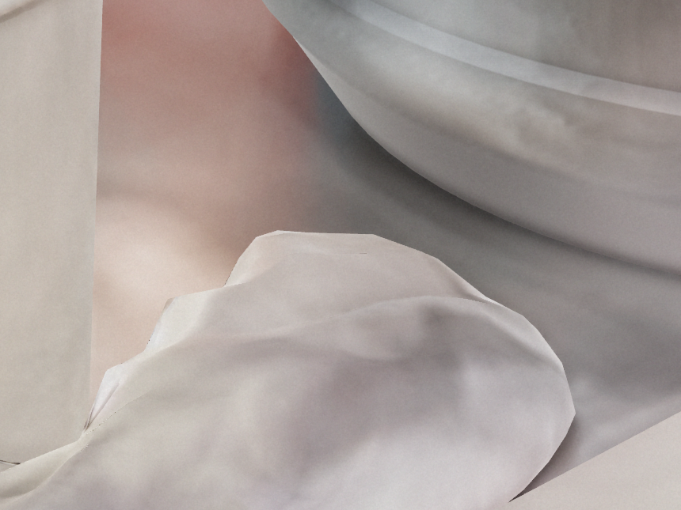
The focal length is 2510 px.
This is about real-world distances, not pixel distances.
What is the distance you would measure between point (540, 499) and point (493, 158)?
0.400ft

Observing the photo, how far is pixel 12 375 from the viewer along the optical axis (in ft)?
1.419

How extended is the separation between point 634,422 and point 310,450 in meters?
0.077

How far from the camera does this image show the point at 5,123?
1.337 ft

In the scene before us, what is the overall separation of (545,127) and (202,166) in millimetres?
113

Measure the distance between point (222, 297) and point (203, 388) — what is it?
3.0 cm

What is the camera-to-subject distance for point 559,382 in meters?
0.462

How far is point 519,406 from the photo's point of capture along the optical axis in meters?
0.447

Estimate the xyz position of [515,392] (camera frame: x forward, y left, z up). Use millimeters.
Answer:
(447, -31, -25)

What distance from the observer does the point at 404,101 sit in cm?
53.1

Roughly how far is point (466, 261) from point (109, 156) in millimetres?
106

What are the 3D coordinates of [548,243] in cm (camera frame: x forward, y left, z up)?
(53.7, -4.5, 0.3)

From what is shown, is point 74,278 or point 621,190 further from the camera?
point 621,190

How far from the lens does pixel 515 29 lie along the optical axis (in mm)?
498

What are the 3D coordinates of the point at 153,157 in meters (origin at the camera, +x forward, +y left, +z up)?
(0.594, 0.044, 0.023)

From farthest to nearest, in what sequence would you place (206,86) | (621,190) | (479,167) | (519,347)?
1. (206,86)
2. (479,167)
3. (621,190)
4. (519,347)

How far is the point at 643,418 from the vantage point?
0.474 meters

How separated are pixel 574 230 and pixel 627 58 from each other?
0.055m

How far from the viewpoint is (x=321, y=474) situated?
1.390ft

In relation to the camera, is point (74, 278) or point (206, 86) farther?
point (206, 86)

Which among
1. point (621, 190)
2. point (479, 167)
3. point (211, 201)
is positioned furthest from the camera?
point (211, 201)

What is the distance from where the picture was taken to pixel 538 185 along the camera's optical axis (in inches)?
20.42

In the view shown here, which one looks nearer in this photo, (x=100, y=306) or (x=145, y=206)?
(x=100, y=306)
